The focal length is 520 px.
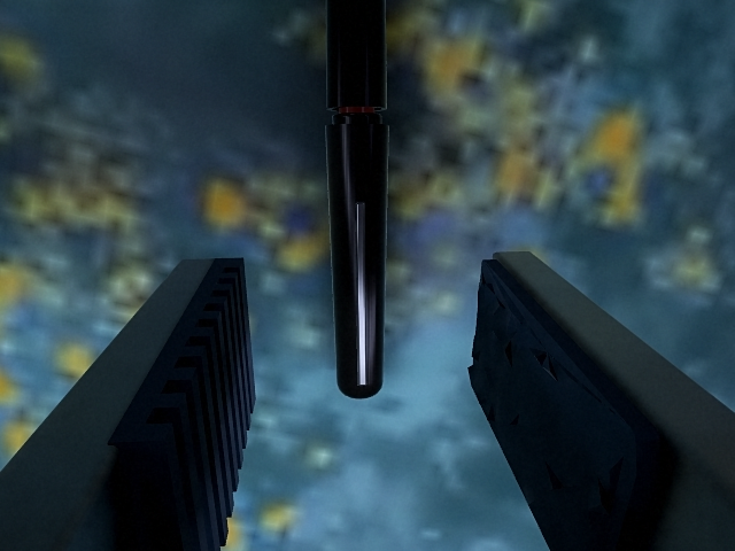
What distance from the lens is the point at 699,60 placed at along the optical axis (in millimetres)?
109

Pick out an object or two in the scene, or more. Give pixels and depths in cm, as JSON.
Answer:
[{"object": "black pen cap", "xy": [351, 177], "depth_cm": 9.6}, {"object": "black pen barrel", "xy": [360, 82], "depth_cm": 9.3}]

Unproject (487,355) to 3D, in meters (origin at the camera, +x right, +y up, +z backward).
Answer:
(0.017, -0.012, -0.075)

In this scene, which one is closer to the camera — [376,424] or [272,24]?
[272,24]

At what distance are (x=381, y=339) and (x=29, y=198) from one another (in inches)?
3.04

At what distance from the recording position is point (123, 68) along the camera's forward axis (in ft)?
0.329

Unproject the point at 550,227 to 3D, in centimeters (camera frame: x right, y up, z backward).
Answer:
(4.1, 1.1, -11.5)

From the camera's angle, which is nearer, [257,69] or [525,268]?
[525,268]

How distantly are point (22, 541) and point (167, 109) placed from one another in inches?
3.55

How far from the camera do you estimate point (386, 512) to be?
0.421 feet

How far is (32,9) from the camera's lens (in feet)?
0.317

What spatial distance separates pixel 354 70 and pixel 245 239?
4.1cm

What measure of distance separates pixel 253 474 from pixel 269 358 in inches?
1.18

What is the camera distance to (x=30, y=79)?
0.326ft

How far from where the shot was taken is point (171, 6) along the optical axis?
9.9 centimetres

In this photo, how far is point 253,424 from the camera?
120 millimetres

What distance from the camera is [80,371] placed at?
0.114 m

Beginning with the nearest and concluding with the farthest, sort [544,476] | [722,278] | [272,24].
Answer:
[544,476] → [272,24] → [722,278]
